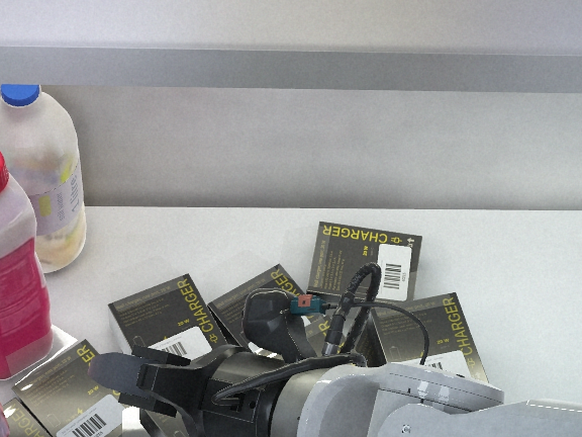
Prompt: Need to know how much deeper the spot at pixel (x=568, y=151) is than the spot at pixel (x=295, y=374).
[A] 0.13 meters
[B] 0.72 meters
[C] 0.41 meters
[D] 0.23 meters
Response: [C]

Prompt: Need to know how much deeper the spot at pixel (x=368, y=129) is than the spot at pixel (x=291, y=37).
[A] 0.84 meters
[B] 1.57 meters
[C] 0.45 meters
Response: [C]

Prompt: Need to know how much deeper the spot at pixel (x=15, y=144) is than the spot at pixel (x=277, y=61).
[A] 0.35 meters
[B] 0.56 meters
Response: [A]

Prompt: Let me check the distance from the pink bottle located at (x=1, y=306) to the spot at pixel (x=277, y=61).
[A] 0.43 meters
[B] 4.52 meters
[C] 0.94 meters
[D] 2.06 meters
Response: [A]

